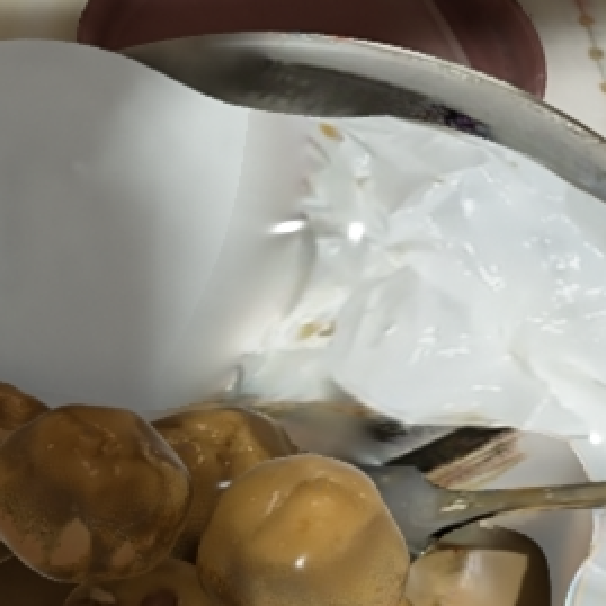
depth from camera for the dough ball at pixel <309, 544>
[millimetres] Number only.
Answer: 237
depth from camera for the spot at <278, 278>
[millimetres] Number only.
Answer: 291
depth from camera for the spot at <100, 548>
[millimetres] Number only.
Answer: 242
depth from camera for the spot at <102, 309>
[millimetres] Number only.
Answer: 294
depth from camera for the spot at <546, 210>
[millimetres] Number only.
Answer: 296
